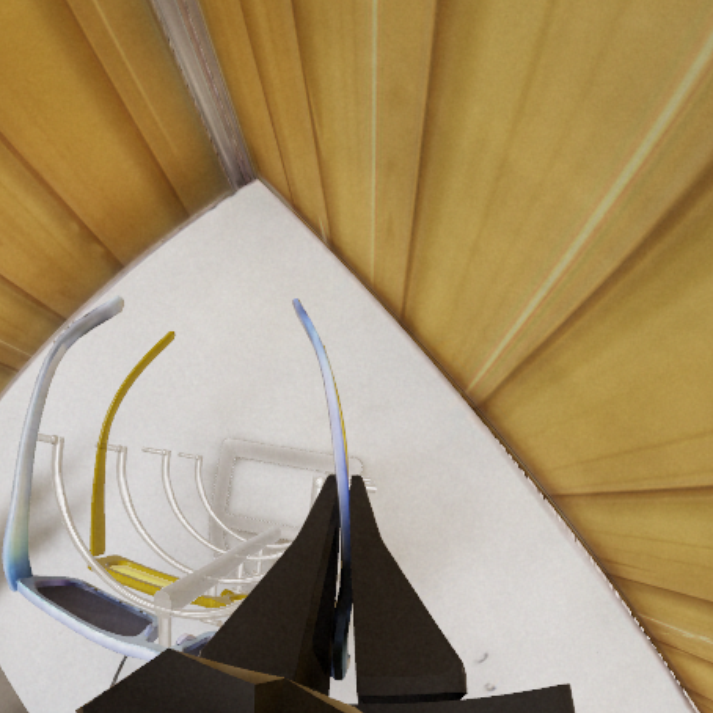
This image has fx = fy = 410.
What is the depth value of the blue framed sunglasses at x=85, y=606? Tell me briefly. 12.7 cm.
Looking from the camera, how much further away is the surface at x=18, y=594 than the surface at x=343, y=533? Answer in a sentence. My estimate is 21.2 cm.
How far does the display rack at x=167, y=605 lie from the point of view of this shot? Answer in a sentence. The camera is 13.2 cm from the display rack at x=167, y=605.
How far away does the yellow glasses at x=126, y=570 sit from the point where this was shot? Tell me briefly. Roughly 19.2 cm from the viewpoint.
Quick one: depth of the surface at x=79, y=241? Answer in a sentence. I'd say 43.0 cm.
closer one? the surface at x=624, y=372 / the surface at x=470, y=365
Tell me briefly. Looks like the surface at x=624, y=372.
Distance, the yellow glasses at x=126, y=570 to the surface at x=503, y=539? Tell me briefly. Roughly 31.8 cm in a straight line.
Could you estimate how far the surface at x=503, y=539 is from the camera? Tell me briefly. Roughly 34.1 cm.
